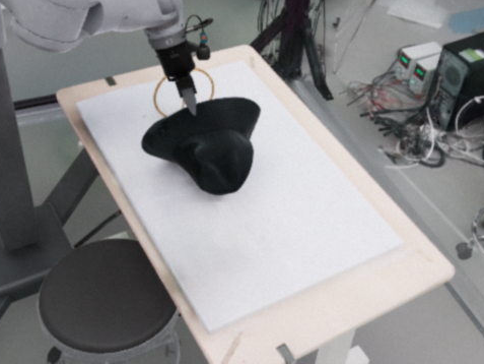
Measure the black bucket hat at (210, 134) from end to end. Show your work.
True size ≈ 21.2 cm
Edges: (176, 111), (252, 162)
Size in pixels = sqrt((252 - 176)^2 + (162 - 111)^2) = 92 px
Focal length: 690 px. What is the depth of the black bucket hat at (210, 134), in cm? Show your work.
Depth = focal length * true size / size in pixels = 690 * 21.2 / 92 = 159.0 cm
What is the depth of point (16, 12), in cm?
106.8
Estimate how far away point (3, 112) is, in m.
1.66
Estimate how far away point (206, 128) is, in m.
1.54
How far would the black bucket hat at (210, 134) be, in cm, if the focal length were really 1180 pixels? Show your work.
Depth = focal length * true size / size in pixels = 1180 * 21.2 / 92 = 271.9 cm
